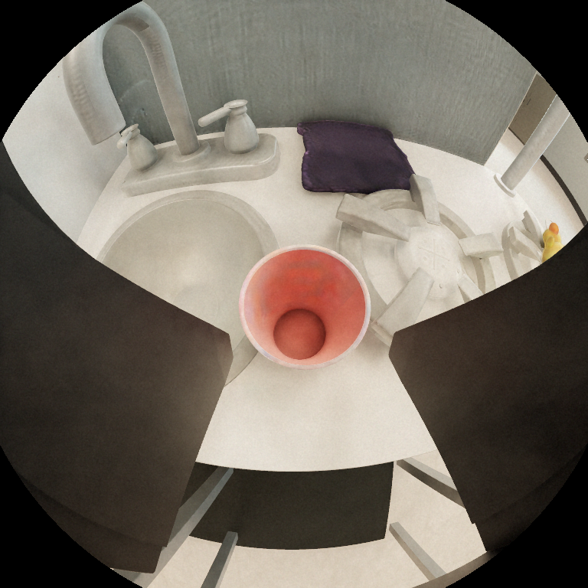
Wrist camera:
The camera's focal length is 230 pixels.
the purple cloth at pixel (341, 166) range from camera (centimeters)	16.4
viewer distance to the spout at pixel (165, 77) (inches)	3.4
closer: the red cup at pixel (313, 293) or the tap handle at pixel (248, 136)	red cup
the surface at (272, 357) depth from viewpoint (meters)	0.065
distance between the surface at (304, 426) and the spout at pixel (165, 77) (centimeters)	23.5
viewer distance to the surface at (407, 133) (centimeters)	19.7
